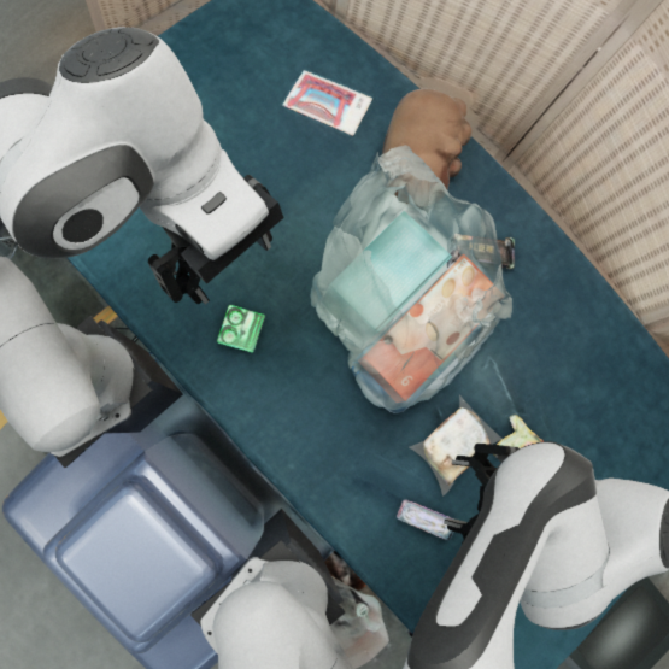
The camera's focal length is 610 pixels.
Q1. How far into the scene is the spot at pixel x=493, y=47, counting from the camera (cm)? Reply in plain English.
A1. 112.8 cm or so.

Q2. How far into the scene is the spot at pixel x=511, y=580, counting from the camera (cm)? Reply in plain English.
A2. 39.4 cm or so.

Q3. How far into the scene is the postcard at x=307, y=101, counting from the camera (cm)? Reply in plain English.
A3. 109.2 cm or so.

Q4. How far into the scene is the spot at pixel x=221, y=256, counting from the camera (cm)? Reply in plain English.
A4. 50.2 cm or so.

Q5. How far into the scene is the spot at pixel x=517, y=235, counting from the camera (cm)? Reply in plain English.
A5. 110.4 cm or so.

